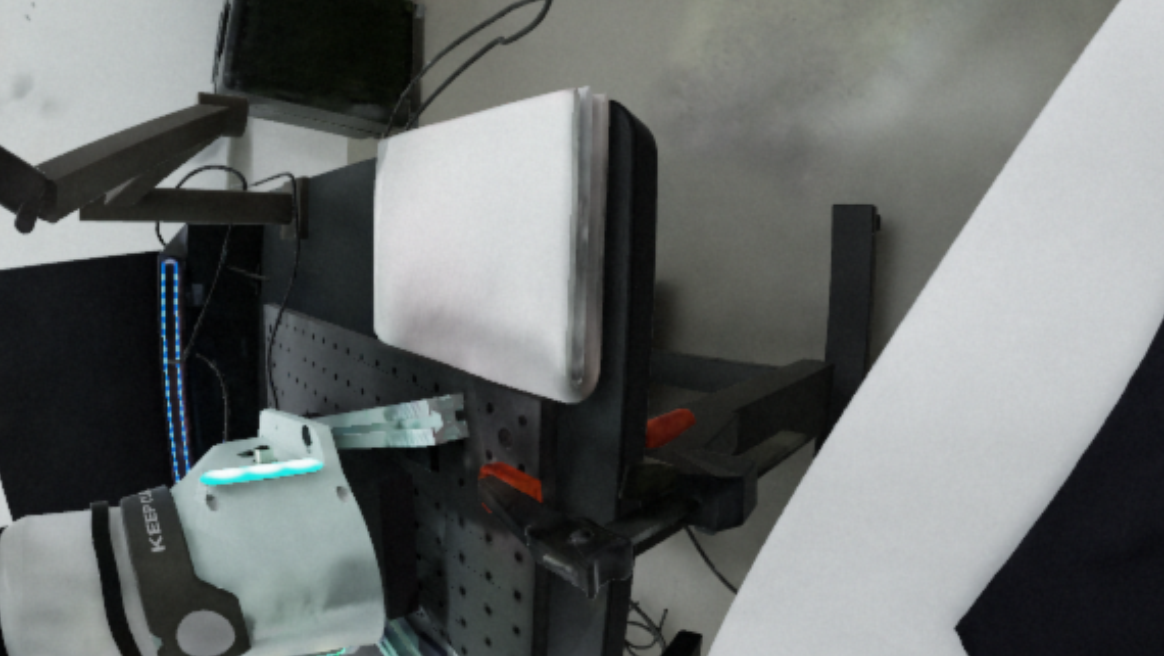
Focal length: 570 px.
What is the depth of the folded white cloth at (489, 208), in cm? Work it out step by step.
Actual size ≈ 12.5 cm
Edges: (484, 377), (493, 108)
Size in pixels = √((493 − 484)² + (377 − 108)²) = 269 px
Distance = focal length × actual size / size in pixels = 570 × 12.5 / 269 = 26.5 cm
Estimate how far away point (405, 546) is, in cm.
34.8
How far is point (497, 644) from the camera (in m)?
0.291
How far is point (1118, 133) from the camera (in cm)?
10.2
